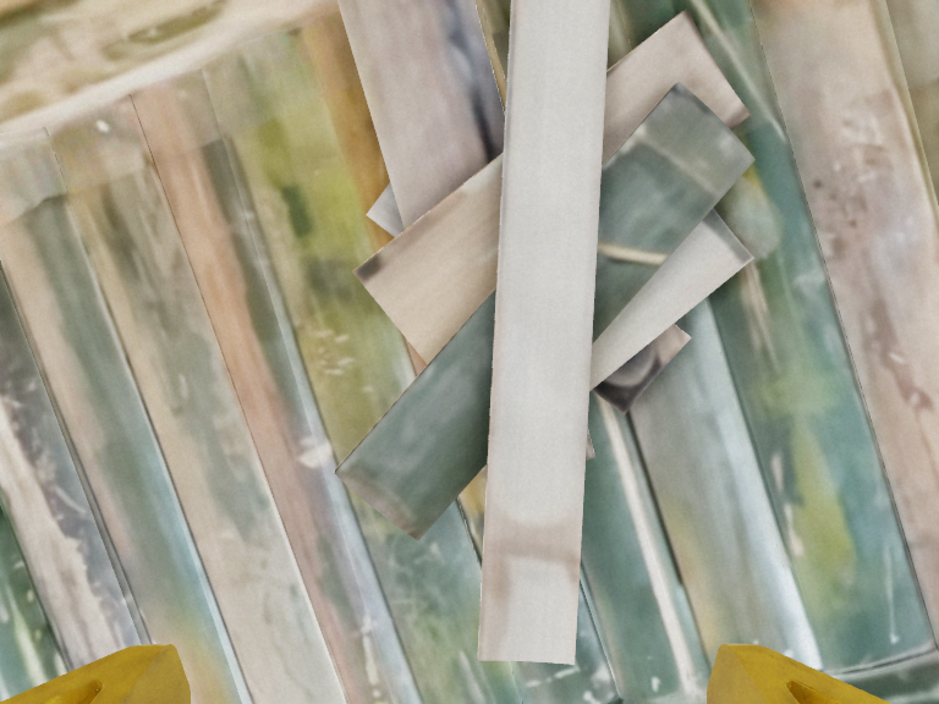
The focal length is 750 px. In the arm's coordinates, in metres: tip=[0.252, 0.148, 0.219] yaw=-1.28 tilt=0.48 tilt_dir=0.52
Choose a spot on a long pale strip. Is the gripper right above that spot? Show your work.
Long pale strip: pixel (569, 66)
Going straight down, the gripper lands at: (521, 397)
Gap right in the image: about 0.017 m
Gap up in the image: about 0.133 m
Image right, in the arm's axes = (cos(yaw), sin(yaw)) = (cos(-1.28), sin(-1.28)) = (0.287, -0.958)
Image up, in the arm's axes = (-sin(yaw), cos(yaw)) = (0.958, 0.287)
Move = gap right * image right + gap up * image up = 0.017 * (0.287, -0.958) + 0.133 * (0.958, 0.287) = (0.132, 0.022) m
New position = tip + move = (0.252, 0.148) + (0.132, 0.022) = (0.384, 0.170) m
Length of the move = sqrt(0.132^2 + 0.022^2) = 0.134 m
Lined up (within 0.02 m)? 0.134 >= 0.02, so no
